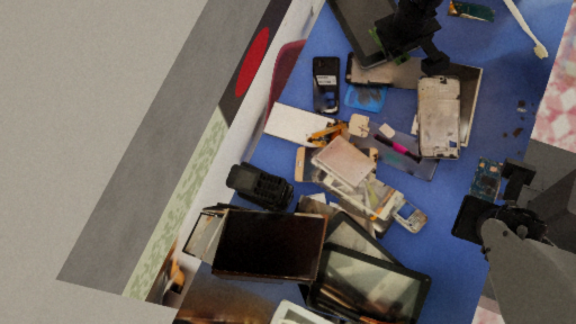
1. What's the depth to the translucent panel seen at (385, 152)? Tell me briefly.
Approximately 1041 mm.
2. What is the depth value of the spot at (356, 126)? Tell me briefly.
1059 mm.
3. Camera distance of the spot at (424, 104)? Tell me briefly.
Close to 1054 mm.
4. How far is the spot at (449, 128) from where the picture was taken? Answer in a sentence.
Its depth is about 1036 mm.
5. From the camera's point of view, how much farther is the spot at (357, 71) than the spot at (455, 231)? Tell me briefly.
Estimated 272 mm.
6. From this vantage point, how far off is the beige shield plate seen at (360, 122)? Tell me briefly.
Depth: 1061 mm.
